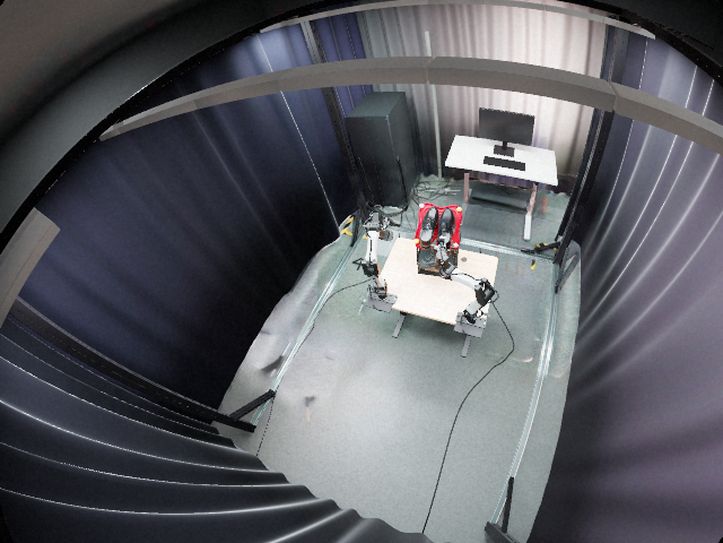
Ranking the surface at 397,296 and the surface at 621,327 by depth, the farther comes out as the surface at 397,296.
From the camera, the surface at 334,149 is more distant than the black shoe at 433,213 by 1.05 m.
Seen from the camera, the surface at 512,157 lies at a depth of 2.66 m.
